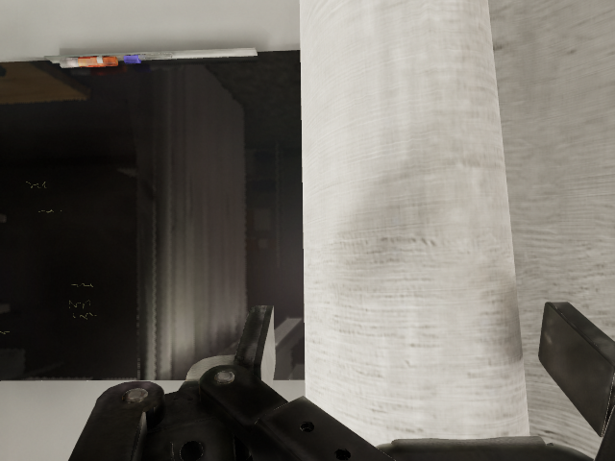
Prompt: Ranking point [360, 269] and point [232, 143] by distance from the camera, which comes out farther?
Response: It would be point [232, 143].

Prompt: How far does the purple-blue marker at [135, 59] lie from the point of view of this shot (metres)?
Response: Roughly 1.33 m.

Prompt: Work out whether point [476, 370] or the orange marker at [112, 60] is the more distant one.
Response: The orange marker at [112, 60] sits farther back.

Prompt: How far does the camera sit from point [171, 354] (metres)?
Response: Somewhere near 1.32 m.

